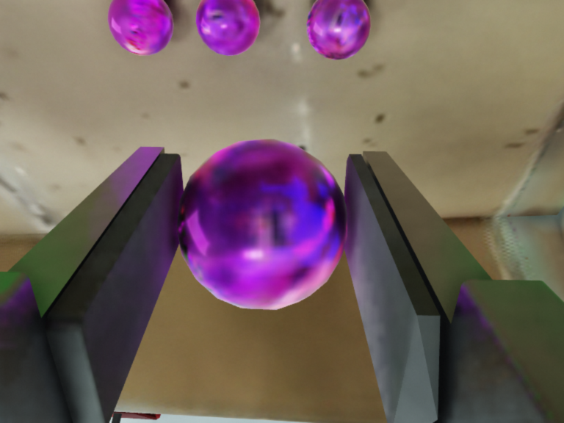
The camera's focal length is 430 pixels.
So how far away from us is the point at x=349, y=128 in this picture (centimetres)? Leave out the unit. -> 27.8
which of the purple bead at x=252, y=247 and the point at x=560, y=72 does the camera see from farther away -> point at x=560, y=72
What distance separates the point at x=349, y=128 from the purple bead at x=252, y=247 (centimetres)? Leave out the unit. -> 22.9
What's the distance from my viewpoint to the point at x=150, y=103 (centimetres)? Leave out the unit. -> 27.0
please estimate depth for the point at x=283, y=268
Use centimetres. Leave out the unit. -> 6.4
